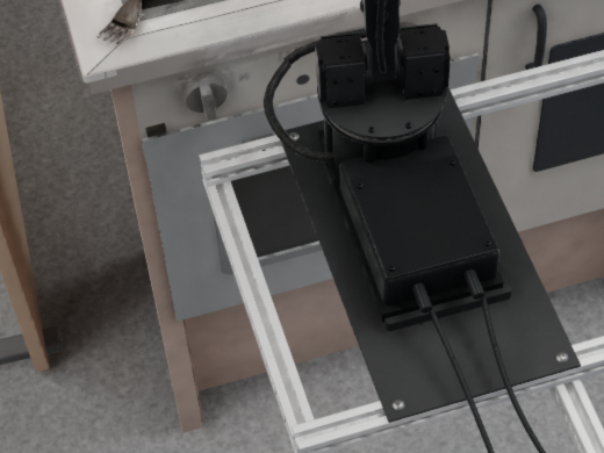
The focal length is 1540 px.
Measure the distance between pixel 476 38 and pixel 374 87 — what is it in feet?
0.96

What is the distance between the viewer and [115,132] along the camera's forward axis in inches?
84.34

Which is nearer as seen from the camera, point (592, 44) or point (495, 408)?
point (592, 44)

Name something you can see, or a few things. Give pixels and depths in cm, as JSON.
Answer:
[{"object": "oven knob", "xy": [194, 92], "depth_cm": 135.7}]

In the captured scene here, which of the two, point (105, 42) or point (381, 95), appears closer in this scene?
point (381, 95)

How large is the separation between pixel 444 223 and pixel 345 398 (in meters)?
0.78

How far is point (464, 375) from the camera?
112.9cm

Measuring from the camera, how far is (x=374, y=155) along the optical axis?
1.17m

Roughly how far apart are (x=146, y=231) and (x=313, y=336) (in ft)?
1.36

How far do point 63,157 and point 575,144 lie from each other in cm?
79.4

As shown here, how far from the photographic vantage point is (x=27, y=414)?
1891mm

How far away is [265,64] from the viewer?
1.38 metres

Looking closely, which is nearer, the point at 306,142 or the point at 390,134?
the point at 390,134

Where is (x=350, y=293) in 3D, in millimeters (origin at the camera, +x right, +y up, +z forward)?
(37, -51, 1174)

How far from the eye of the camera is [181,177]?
1.46 meters

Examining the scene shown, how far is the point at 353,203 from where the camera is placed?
116.2 centimetres

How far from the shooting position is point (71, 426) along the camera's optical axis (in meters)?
1.88

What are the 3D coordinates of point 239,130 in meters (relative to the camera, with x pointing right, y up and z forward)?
(-0.058, 0.089, 1.434)
